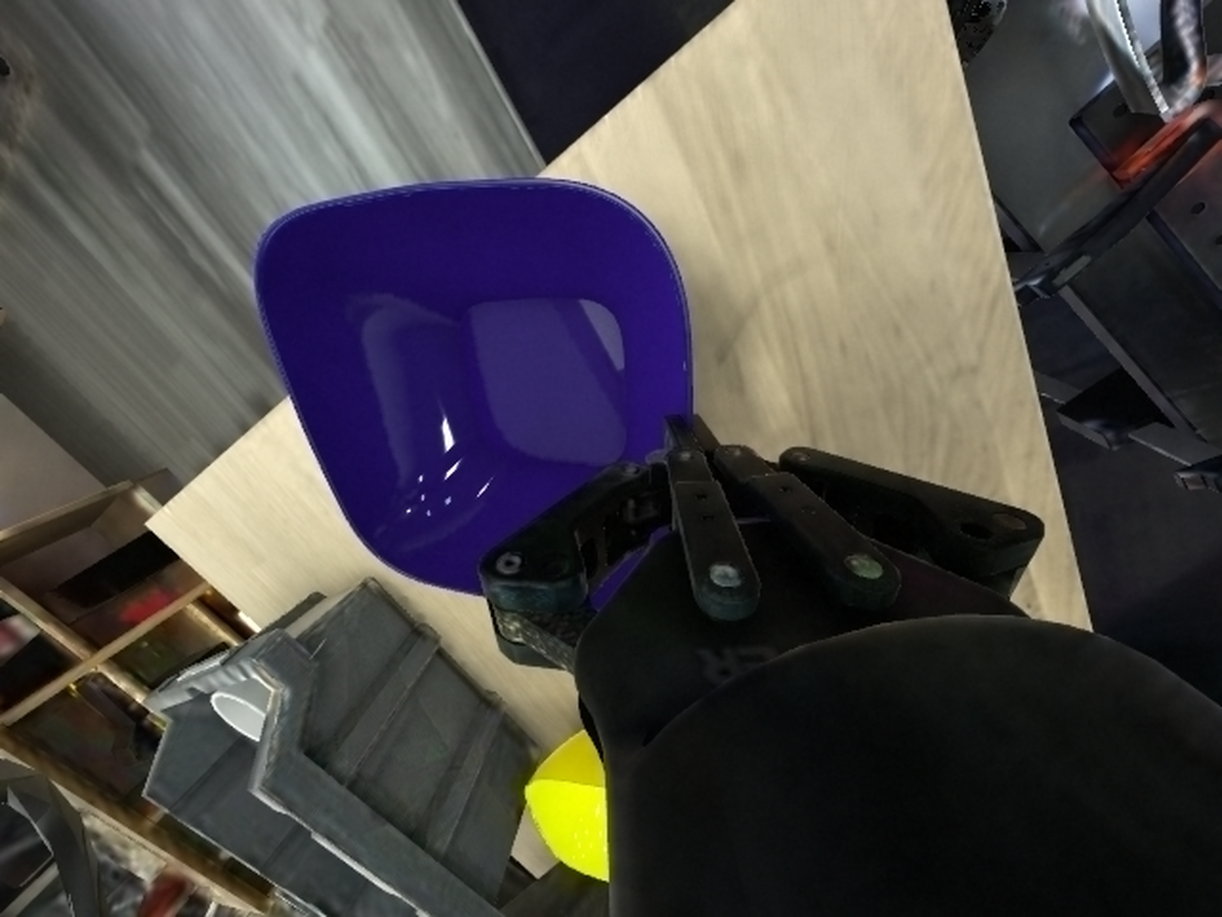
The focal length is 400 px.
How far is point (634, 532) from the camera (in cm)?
12.4
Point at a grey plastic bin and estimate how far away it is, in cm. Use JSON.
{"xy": [369, 759], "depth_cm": 35.4}
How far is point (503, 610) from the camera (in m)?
0.09
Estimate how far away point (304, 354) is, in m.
0.20
